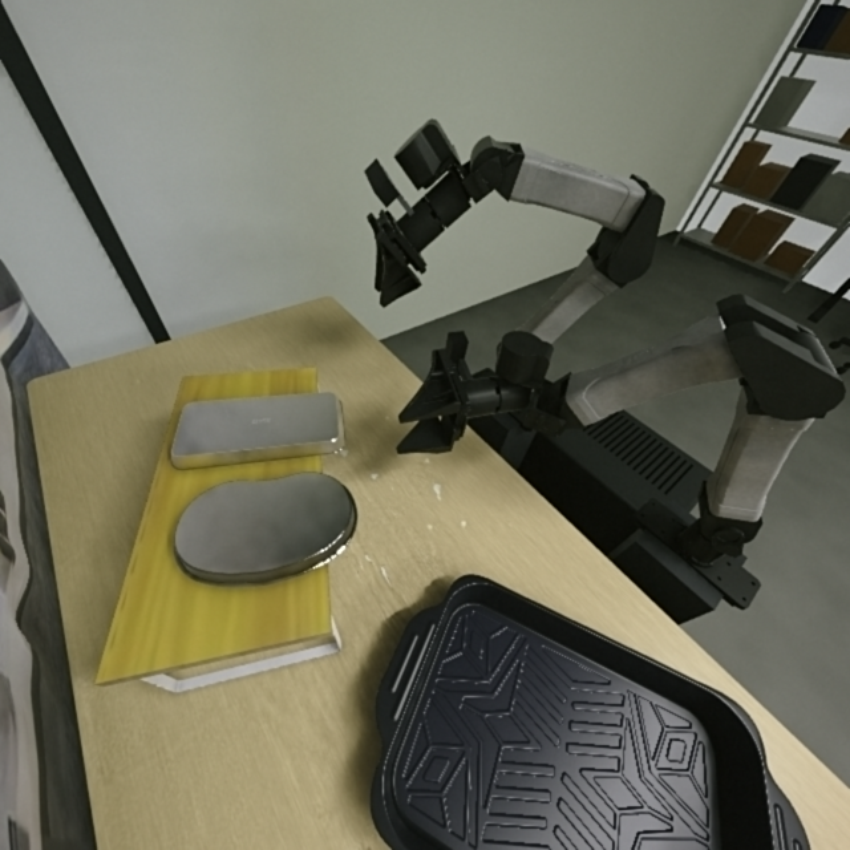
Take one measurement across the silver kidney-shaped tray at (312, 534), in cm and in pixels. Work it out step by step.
True size ≈ 11.9 cm
Edges: (259, 481), (272, 584)
Apparent size = √((272 - 259)² + (584 - 481)²) = 104 px
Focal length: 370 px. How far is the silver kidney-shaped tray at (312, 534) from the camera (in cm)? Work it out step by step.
Depth = focal length × true size / apparent size = 370 × 11.9 / 104 = 42.3 cm
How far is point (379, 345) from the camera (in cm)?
93.8
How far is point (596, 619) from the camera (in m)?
0.554
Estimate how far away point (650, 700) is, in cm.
49.1
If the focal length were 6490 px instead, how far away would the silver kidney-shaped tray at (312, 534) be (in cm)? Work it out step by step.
Depth = focal length × true size / apparent size = 6490 × 11.9 / 104 = 742.6 cm
